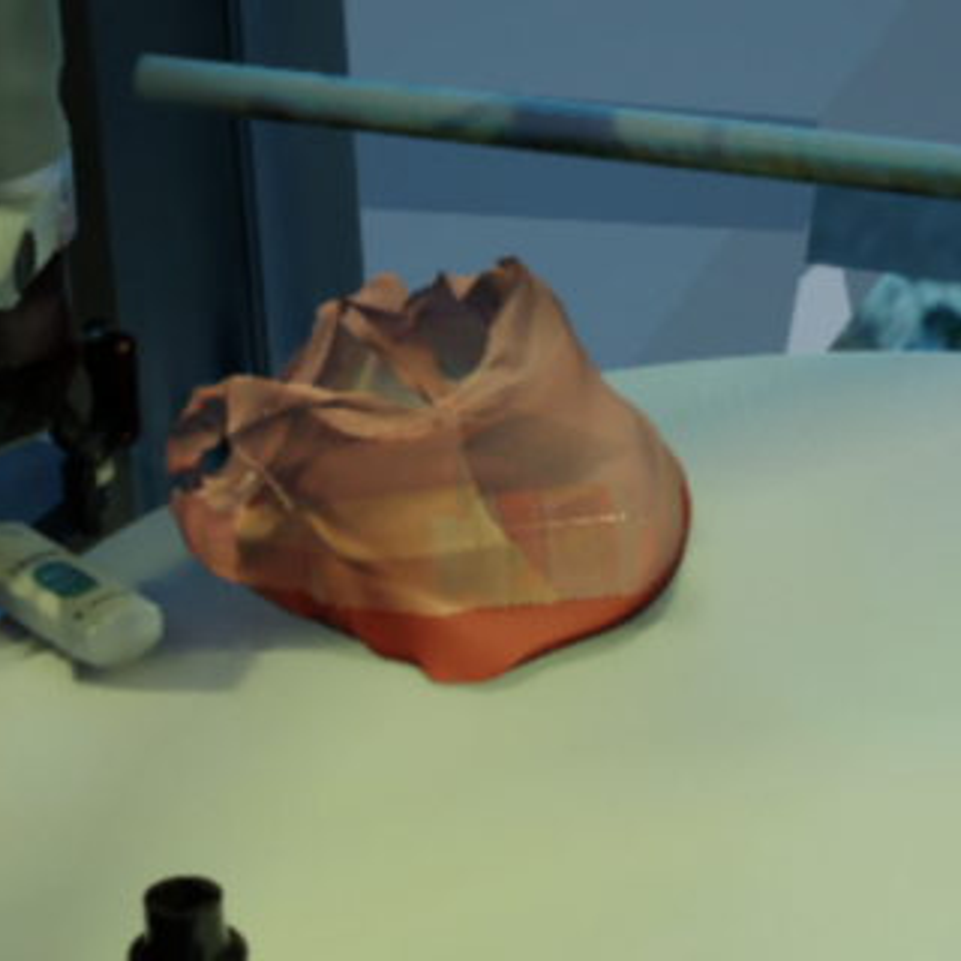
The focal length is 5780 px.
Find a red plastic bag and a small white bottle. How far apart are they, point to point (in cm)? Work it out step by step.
Red plastic bag: at (367, 482), depth ≈ 271.3 cm
Small white bottle: at (88, 620), depth ≈ 275.2 cm
Gap in the image plane ≈ 15.0 cm
Depth gap = 275.2 − 271.3 = 3.9 cm
Distance = √(gap in the image plane² + depth gap²) = √(15.0² + 3.9²) = 15.5 cm
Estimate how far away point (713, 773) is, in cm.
265.4
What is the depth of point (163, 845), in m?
2.613
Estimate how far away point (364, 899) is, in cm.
256.5
